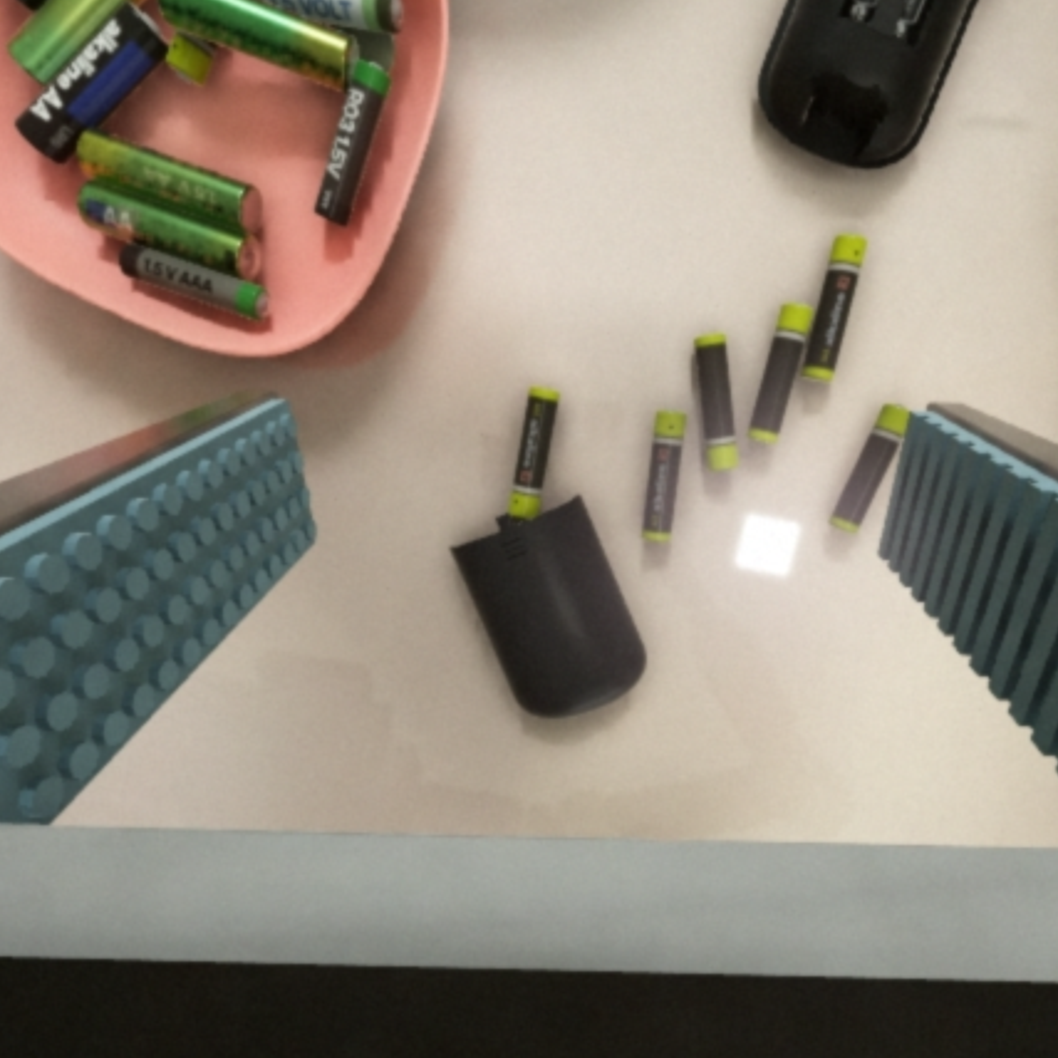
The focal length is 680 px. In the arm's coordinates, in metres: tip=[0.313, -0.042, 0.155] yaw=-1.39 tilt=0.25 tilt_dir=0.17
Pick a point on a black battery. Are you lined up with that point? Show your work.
Black battery: at (358, 144)
Where the gripper would land: (602, 437)
Gap right in the image ≈ -0.073 m
Gap up in the image ≈ 0.084 m
Image right, in the arm's axes = (cos(yaw), sin(yaw)) = (cos(-1.39), sin(-1.39)) = (0.180, -0.984)
Image up, in the arm's axes = (-sin(yaw), cos(yaw)) = (0.984, 0.180)
Move = gap right × image right + gap up × image up = -0.073 × (0.180, -0.984) + 0.084 × (0.984, 0.180) = (0.070, 0.087) m
Goal = tip + move = (0.313, -0.042) + (0.070, 0.087) = (0.383, 0.045) m
Length of the move = √(0.070² + 0.087²) = 0.112 m
Lined up (within 0.02 m)? 0.112 ≥ 0.02, so no
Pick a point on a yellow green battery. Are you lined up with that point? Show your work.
Yellow green battery: at (55, 38)
Where the gripper would land: (602, 437)
Gap right in the image ≈ -0.156 m
Gap up in the image ≈ 0.109 m
Image right, in the arm's axes = (cos(yaw), sin(yaw)) = (cos(-1.39), sin(-1.39)) = (0.180, -0.984)
Image up, in the arm's axes = (-sin(yaw), cos(yaw)) = (0.984, 0.180)
Move = gap right × image right + gap up × image up = -0.156 × (0.180, -0.984) + 0.109 × (0.984, 0.180) = (0.079, 0.173) m
Goal = tip + move = (0.313, -0.042) + (0.079, 0.173) = (0.392, 0.131) m
Length of the move = √(0.079² + 0.173²) = 0.190 m
Lined up (within 0.02 m)? 0.190 ≥ 0.02, so no
